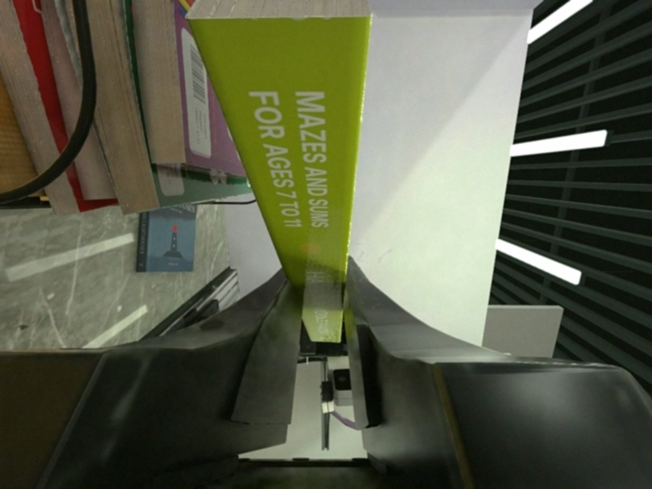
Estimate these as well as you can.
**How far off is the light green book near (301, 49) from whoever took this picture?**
Roughly 3.4 centimetres

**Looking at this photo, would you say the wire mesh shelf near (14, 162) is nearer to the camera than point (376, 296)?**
No

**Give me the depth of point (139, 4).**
Roughly 13.2 centimetres

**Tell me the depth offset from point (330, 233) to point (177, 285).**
Roughly 49.5 centimetres

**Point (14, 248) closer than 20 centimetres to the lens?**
No

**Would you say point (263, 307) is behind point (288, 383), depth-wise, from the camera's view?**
No

